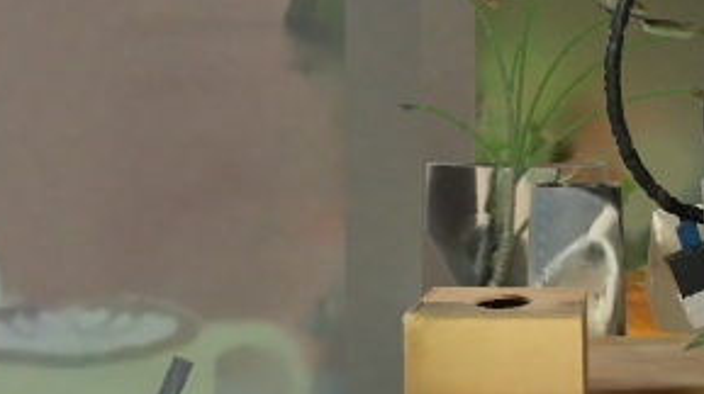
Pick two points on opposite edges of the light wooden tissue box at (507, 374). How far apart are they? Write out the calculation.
Real size ~ 11.4 cm
Opposite edges: (404, 374), (586, 374)
Size in the image = 586 - 404 = 182 px
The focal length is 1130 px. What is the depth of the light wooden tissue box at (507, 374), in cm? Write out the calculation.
Depth = focal length * real size / size in the image = 1130 * 11.4 / 182 = 70.8 cm
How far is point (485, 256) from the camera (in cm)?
127.4
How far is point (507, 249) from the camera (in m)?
1.26
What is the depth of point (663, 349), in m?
1.01
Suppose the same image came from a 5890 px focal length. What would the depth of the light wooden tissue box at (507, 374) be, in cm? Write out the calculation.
Depth = focal length * real size / size in the image = 5890 * 11.4 / 182 = 368.9 cm
